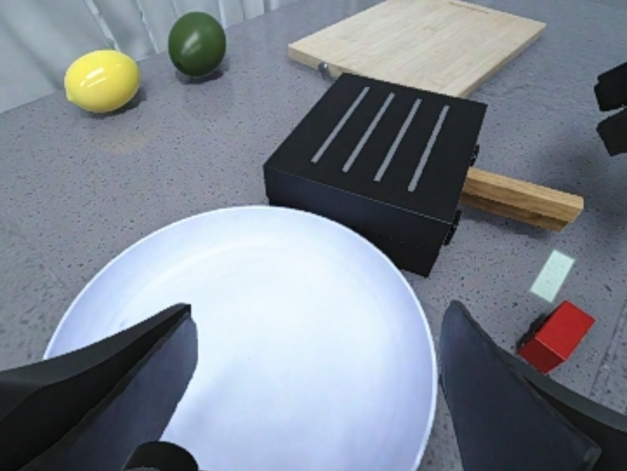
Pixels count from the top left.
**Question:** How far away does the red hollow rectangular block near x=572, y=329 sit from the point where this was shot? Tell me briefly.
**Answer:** About 219 millimeters.

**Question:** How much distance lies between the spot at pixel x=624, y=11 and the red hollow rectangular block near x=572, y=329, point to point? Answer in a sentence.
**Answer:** I get 728 millimeters.

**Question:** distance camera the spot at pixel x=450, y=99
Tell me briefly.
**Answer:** About 324 millimeters.

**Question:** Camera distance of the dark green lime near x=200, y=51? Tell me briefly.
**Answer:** Close to 433 millimeters.

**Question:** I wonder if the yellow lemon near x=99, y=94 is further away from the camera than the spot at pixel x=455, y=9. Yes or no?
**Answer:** No.

